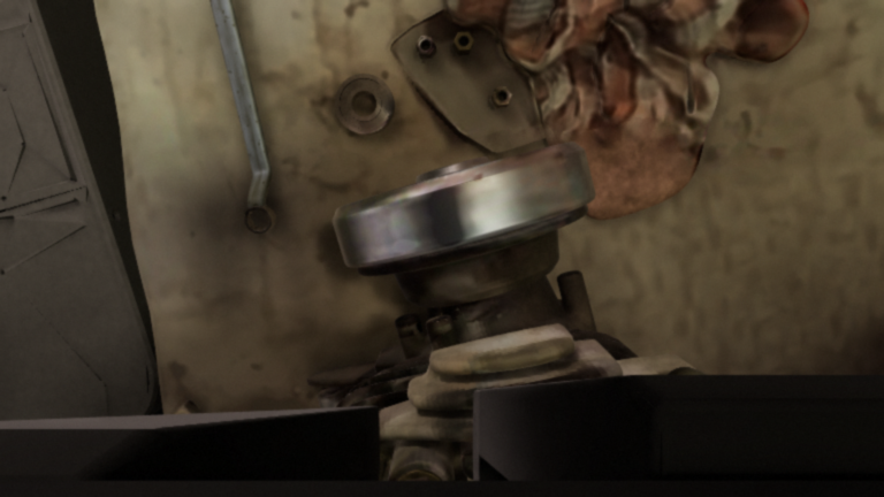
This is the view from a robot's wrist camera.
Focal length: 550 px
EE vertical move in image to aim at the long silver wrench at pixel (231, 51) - up
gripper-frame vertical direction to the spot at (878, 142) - up
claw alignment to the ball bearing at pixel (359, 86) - 1.8 inches to the left, then 4.1 inches up
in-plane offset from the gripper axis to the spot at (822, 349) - 9.6 inches to the right, then 2.2 inches down
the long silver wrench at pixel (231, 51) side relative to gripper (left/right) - left
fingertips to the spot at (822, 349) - 13.8 inches
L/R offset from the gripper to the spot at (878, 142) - 10.6 inches to the right
